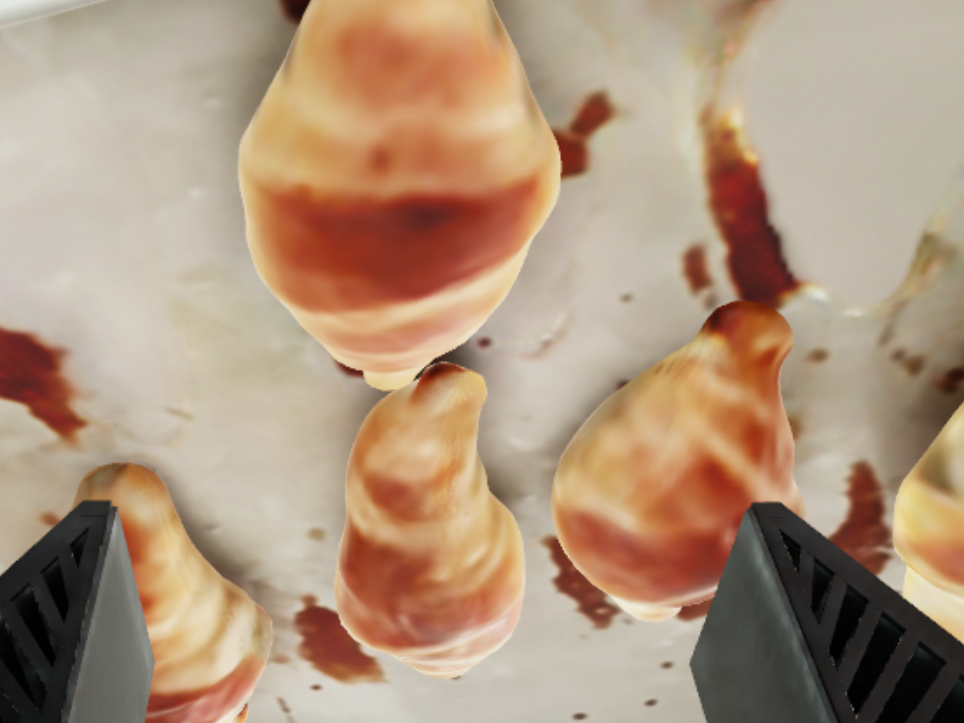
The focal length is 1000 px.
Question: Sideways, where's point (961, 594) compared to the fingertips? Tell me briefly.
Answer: 10.6 centimeters right.

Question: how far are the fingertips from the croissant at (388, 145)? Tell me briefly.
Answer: roughly 5.3 centimeters

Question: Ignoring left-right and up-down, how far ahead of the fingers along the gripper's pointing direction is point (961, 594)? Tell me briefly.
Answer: 4.5 centimeters forward.

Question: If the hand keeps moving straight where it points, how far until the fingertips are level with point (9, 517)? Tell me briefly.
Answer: Close to 7.8 centimeters.

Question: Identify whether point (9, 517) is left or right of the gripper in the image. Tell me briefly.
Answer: Confirmed: left.

